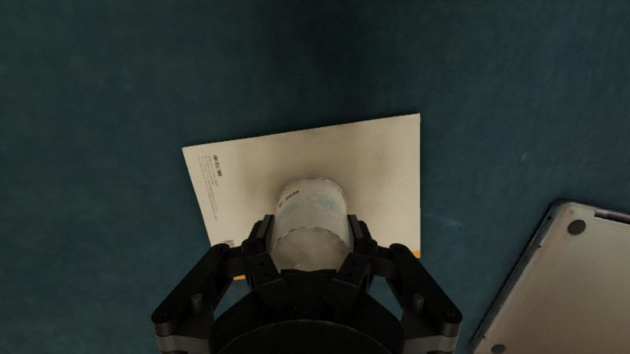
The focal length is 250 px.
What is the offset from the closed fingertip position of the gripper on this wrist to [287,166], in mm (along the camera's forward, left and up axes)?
(21, 21, 49)

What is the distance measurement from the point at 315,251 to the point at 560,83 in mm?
250

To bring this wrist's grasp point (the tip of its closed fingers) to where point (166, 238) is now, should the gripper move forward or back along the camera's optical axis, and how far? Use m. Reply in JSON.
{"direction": "forward", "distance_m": 0.055}

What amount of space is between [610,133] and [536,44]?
0.114 m

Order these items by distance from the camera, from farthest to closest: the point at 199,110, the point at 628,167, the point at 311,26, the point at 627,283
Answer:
the point at 627,283 → the point at 628,167 → the point at 199,110 → the point at 311,26

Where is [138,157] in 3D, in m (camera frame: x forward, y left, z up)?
(0.233, 0.163, 0.018)

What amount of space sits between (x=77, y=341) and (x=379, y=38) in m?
0.472

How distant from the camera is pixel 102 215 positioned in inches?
9.93

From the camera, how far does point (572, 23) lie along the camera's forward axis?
20.0 cm

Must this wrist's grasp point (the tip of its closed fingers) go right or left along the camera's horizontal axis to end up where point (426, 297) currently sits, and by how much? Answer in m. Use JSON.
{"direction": "right", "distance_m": 0.057}

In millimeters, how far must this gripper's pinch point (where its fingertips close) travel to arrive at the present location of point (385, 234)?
88

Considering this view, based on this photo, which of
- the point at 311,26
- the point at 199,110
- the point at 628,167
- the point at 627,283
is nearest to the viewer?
the point at 311,26

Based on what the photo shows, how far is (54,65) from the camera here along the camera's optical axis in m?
0.207

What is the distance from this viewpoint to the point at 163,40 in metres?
0.202

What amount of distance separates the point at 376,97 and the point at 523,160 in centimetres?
15.4

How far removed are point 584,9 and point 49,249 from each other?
534 mm

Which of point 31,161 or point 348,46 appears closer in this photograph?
point 348,46

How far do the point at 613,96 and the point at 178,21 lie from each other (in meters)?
0.369

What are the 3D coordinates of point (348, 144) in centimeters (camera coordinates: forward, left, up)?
(22.2, -2.9, 2.9)

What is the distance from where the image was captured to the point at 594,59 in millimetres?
209

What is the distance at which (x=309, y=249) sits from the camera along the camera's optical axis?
163 millimetres

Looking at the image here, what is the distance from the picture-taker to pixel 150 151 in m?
0.231

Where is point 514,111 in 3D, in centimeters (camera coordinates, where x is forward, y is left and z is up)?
(22.2, -17.6, 5.7)

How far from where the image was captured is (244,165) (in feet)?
0.745

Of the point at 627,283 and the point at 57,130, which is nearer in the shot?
the point at 57,130

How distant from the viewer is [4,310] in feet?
0.953

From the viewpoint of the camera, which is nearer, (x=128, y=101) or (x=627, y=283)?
(x=128, y=101)
